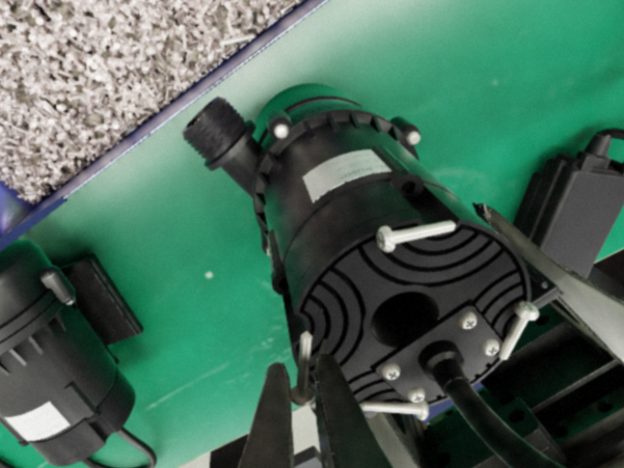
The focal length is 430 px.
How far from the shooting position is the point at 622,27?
10.76 inches

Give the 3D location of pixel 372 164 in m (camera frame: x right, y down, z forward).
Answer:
(0.018, -0.021, 0.130)

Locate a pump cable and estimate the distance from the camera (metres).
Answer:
(484, 421), 0.098 metres

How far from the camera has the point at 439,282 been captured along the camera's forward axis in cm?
11.2

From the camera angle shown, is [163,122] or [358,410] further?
[163,122]

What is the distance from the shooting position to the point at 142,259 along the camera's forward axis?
11.53 inches

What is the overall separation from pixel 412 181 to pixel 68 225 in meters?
0.243

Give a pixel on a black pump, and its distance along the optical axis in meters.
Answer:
(57,326), 0.237 meters

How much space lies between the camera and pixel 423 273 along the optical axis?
0.355 ft

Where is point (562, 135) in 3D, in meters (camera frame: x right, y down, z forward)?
(0.168, -0.067, 0.300)

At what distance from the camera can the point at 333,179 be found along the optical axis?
0.129 metres

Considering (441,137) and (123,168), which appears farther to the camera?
(441,137)

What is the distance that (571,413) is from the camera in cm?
19.5

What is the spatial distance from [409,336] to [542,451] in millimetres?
102

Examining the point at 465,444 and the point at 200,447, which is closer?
the point at 465,444

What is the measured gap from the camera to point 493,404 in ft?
0.684

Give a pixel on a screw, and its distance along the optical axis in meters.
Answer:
(298,393), 0.104 meters

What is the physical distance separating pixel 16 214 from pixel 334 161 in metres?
0.208

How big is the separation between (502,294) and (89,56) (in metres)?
0.225

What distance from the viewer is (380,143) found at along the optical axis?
6.01 inches
